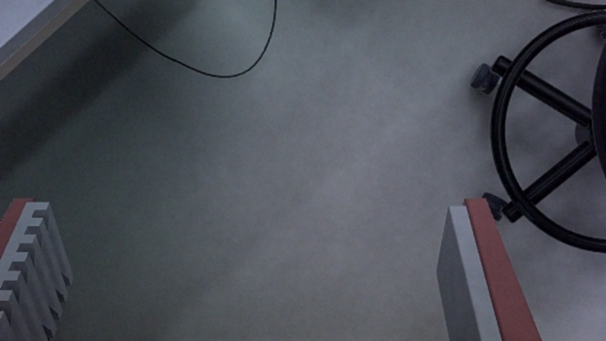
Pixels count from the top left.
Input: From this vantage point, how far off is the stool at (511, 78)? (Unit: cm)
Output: 93.5
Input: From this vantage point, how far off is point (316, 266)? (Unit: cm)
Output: 103.9
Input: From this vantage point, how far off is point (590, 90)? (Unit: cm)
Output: 104.0
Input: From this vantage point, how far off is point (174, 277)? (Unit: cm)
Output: 103.9
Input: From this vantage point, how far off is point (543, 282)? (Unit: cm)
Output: 103.9
